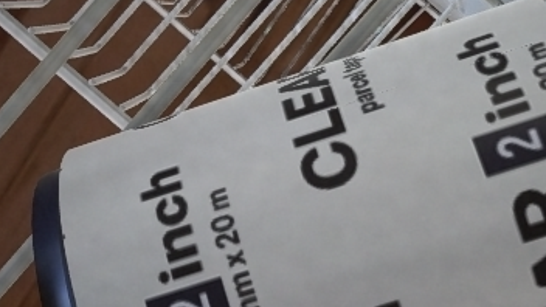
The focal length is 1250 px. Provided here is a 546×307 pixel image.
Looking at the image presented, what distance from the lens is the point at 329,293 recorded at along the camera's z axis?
10.8 cm

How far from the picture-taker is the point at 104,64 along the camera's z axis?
3.052ft

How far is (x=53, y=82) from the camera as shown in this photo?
933 mm

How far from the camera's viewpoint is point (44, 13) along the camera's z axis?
0.93 meters

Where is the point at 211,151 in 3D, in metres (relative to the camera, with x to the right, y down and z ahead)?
(-0.006, 0.000, 0.116)

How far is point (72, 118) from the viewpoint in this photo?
936 millimetres

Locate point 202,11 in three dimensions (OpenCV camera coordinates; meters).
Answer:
(-0.052, -0.105, 0.924)

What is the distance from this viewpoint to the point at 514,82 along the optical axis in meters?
0.11

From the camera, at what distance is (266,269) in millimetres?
109

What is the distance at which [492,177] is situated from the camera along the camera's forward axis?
4.24 inches

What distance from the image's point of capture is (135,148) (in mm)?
120
